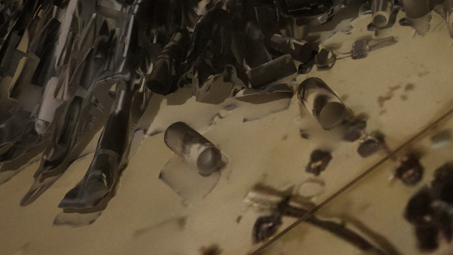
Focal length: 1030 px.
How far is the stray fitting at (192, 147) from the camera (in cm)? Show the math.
Actual size ≈ 2.8 cm
Endpoints: (183, 160), (202, 135)
Size in the image = √((202 − 183)² + (160 − 135)²) = 31 px
Depth = focal length × actual size ÷ size in the image = 1030 × 2.8 ÷ 31 = 93.0 cm
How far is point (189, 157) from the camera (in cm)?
92.1
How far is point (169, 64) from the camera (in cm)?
103.0
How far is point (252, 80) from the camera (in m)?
1.010
